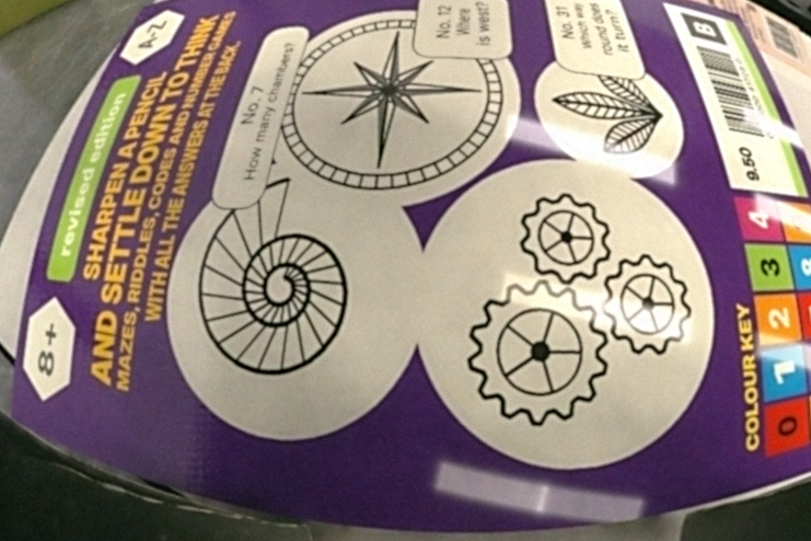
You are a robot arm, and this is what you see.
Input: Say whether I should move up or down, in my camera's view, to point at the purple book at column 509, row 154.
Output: Up
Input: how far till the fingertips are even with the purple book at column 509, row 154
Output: 11 millimeters
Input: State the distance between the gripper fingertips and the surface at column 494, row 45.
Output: 99 millimeters
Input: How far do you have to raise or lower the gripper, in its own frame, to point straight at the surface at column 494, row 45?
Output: 97 millimeters up
